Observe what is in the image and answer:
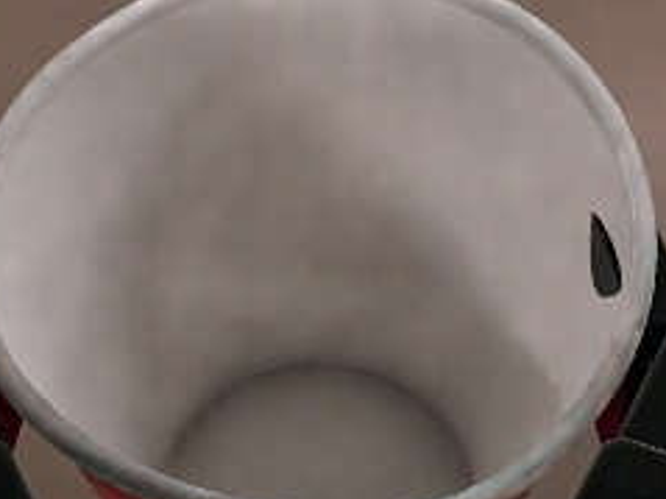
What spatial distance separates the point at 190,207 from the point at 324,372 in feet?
0.164

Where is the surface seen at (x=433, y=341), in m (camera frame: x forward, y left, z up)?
(0.201, -0.016, -0.014)

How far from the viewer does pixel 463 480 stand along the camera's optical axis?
0.675 feet

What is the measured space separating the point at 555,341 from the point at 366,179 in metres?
0.037

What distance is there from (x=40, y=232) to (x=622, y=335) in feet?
0.223

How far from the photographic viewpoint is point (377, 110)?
17.0cm

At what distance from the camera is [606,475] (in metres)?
0.099

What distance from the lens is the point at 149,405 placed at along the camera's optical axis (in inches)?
7.68

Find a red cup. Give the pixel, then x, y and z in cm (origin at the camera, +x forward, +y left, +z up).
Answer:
(280, 310), at (20.5, 0.9, -1.0)

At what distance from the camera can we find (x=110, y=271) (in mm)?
170

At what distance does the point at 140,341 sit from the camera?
0.186 meters

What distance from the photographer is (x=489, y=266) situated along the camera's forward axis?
0.178 meters

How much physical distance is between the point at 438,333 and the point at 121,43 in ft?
0.243

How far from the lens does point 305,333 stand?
0.211 m

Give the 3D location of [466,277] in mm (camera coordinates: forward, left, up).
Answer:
(184, -19, -4)
